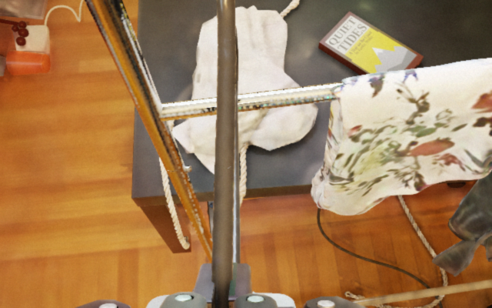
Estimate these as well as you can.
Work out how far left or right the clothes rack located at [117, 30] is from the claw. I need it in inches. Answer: left by 3.3 in
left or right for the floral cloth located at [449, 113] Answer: right
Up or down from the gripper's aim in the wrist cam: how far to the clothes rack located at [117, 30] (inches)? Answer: up by 5.1 in
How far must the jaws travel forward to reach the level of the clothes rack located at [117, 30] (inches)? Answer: 6.8 in
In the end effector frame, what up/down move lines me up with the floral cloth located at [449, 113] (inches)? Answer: up by 3.0 in
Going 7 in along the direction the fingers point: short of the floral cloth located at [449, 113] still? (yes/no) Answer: yes
